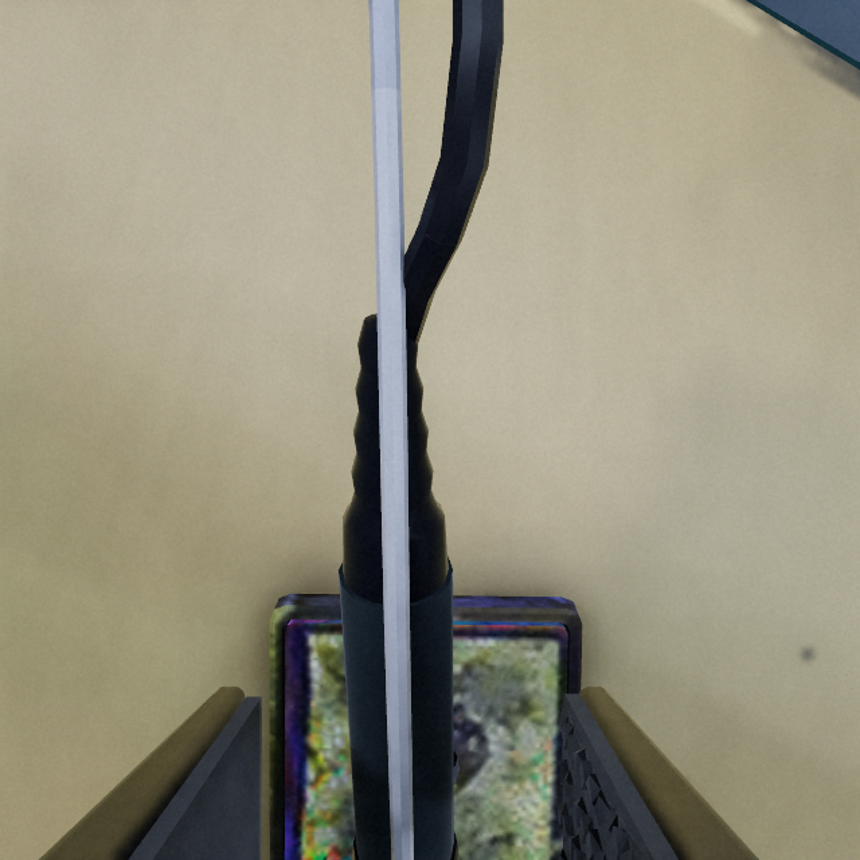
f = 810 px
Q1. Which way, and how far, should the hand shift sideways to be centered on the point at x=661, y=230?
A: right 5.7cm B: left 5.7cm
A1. A

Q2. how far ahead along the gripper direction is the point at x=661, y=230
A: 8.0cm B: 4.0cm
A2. A

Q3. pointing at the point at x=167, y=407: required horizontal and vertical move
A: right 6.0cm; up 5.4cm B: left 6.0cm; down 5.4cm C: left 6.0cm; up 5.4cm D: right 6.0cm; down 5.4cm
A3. C

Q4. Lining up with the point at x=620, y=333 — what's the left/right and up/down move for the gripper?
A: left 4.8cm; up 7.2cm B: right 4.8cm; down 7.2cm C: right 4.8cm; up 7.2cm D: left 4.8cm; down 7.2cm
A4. C

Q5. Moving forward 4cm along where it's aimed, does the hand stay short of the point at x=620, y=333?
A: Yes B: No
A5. A

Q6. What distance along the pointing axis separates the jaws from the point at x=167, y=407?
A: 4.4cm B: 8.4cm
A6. B

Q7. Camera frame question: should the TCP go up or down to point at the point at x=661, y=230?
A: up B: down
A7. A

